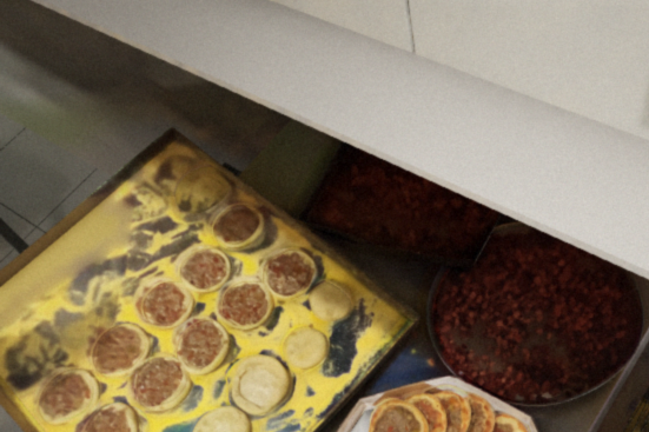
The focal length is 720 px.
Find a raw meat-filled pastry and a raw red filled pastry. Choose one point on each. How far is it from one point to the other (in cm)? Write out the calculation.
Raw meat-filled pastry: at (126, 347), depth ≈ 129.4 cm
Raw red filled pastry: at (78, 400), depth ≈ 125.3 cm
Offset in the image plane ≈ 11.3 cm
Depth offset = 129.4 − 125.3 = 4.1 cm
Distance = √(offset in the image plane² + depth offset²) = √(11.3² + 4.1²) = 12.0 cm
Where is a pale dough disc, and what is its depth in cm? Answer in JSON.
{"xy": [234, 431], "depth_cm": 118.7}
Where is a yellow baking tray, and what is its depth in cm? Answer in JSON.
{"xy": [100, 280], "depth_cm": 138.8}
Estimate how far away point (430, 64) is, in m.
0.983
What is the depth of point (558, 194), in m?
0.840
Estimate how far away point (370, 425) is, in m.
1.148
